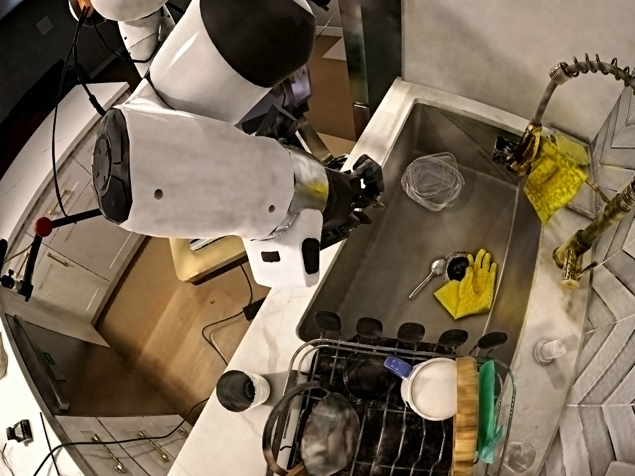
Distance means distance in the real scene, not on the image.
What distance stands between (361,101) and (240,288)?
3.737ft

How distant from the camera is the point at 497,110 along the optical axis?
27.59 inches

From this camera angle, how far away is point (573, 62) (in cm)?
44.5

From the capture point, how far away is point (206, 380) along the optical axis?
4.596 ft

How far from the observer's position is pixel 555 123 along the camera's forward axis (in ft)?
2.02

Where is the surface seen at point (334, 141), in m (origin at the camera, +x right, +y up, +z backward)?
(0.117, 0.659, -1.980)

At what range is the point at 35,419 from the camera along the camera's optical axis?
499 millimetres

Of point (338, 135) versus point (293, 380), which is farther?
point (338, 135)

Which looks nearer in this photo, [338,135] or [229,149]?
[229,149]

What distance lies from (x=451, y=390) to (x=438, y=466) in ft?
0.69

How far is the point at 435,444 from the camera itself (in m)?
0.40

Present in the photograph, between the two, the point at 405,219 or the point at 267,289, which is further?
the point at 267,289

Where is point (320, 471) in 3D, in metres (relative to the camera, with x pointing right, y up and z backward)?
(0.004, -0.304, -0.308)

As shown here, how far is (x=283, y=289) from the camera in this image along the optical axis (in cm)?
57.6

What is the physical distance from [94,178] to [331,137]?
1982mm

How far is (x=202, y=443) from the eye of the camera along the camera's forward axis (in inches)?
17.96

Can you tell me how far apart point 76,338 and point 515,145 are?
2.09 m
